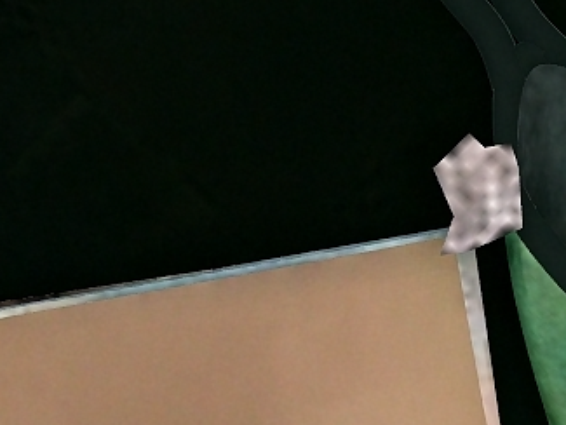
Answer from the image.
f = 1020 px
distance from camera to point column 235, row 7: 245 mm
viewer distance to point column 300, row 87: 248 mm
depth at point column 232, row 67: 246 mm
